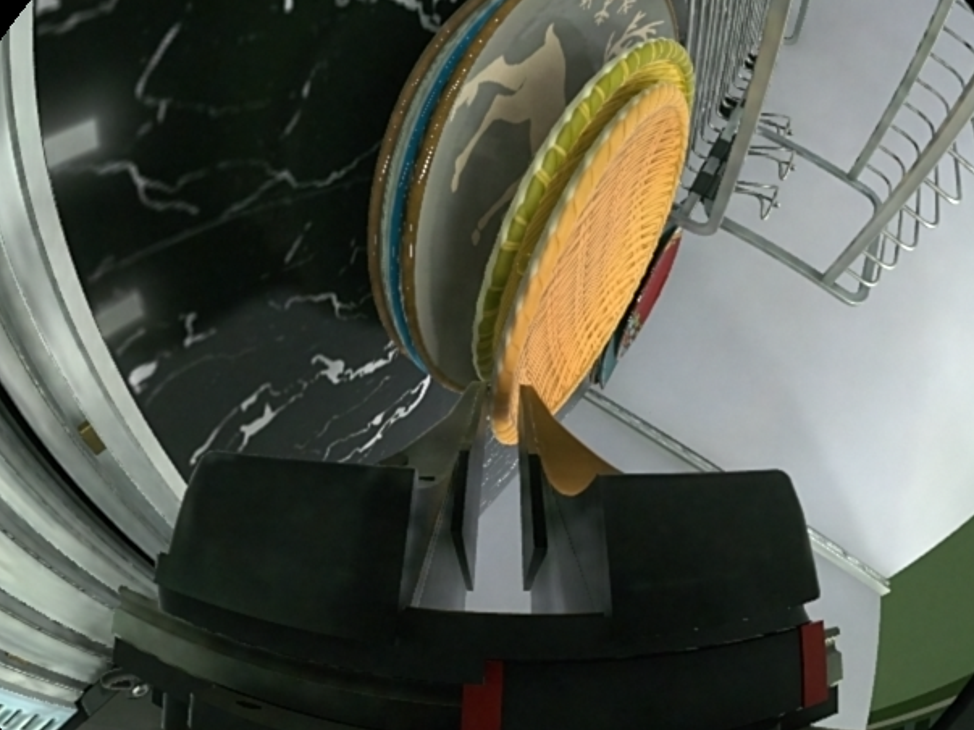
**Question:** can u tell if the silver metal dish rack at (726, 151) is left or right of gripper
**Answer:** right

**Question:** Along the gripper's pointing direction, would the silver metal dish rack at (726, 151) lie beyond a 8 in advance? (yes/no)
**Answer:** yes

